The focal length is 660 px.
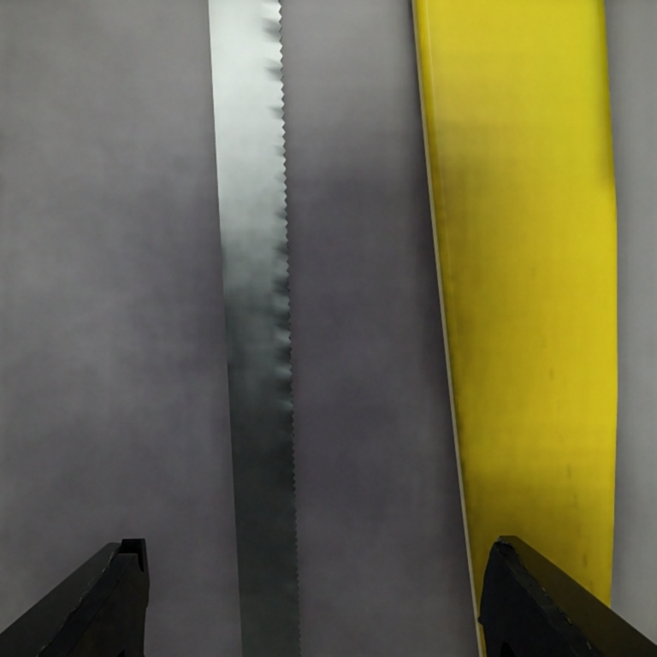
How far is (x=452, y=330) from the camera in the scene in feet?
0.359

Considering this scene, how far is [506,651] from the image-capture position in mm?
85

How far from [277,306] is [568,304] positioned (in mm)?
49

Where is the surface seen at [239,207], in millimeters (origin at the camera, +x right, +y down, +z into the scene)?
(-15, -21, 112)

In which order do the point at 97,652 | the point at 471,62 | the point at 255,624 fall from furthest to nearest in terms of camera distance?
1. the point at 255,624
2. the point at 471,62
3. the point at 97,652

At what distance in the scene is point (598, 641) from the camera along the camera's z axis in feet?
0.212

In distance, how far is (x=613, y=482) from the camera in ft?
0.378

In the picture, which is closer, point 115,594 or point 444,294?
point 115,594

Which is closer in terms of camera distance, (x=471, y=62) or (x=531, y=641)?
(x=531, y=641)

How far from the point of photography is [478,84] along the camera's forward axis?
0.333 ft

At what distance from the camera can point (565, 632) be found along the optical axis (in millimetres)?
66

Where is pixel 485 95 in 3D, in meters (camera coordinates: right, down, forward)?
(0.024, -0.036, 0.102)

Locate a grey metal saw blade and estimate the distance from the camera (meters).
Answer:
(257, 352), 0.118 meters

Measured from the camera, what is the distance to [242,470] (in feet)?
0.401

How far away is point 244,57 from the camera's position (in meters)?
0.107

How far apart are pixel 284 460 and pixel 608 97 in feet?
0.269

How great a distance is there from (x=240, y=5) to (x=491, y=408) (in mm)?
78
